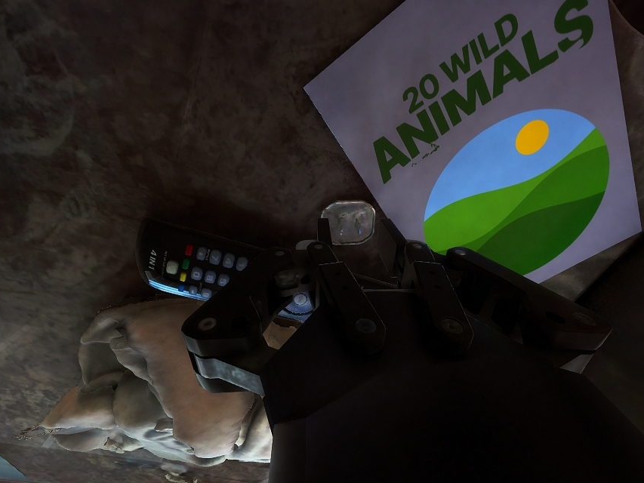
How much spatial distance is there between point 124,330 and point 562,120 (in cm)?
32.8

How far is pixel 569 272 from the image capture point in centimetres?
22.6

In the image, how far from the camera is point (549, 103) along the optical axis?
0.161 metres

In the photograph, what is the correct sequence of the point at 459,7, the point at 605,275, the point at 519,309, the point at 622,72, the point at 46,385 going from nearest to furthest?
the point at 519,309, the point at 459,7, the point at 622,72, the point at 605,275, the point at 46,385

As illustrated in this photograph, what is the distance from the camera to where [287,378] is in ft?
0.220

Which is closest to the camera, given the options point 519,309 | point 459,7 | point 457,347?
point 457,347

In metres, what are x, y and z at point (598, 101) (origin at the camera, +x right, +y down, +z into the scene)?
(0.167, -0.085, 0.163)

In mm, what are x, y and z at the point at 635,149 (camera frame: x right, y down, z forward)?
(211, -62, 181)

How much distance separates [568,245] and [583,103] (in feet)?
0.339

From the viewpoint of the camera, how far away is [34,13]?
0.132 meters

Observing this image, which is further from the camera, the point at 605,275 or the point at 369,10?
the point at 605,275

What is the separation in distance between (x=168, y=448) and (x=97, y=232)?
20.1cm

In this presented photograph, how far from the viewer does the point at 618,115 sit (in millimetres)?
167

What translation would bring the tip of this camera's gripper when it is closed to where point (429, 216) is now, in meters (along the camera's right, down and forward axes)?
(0.057, -0.011, 0.016)

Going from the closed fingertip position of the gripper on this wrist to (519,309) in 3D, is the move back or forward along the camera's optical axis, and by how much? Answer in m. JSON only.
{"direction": "back", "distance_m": 0.075}

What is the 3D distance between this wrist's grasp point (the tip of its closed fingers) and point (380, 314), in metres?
0.090

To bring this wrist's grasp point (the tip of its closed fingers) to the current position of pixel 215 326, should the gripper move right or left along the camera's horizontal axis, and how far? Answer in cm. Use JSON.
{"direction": "left", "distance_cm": 5.2}

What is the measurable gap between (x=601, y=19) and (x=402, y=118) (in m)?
0.112

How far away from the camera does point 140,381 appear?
8.16 inches

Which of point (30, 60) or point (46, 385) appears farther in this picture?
point (46, 385)

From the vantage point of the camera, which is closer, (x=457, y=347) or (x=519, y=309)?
(x=457, y=347)

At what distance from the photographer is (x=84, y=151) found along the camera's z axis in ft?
0.532

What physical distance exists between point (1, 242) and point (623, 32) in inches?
16.55

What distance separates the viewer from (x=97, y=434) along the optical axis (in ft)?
0.719

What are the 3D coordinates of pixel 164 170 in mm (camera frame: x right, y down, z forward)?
(-103, -46, 170)

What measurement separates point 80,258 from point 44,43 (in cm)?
13.6

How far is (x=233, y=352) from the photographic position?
0.079m
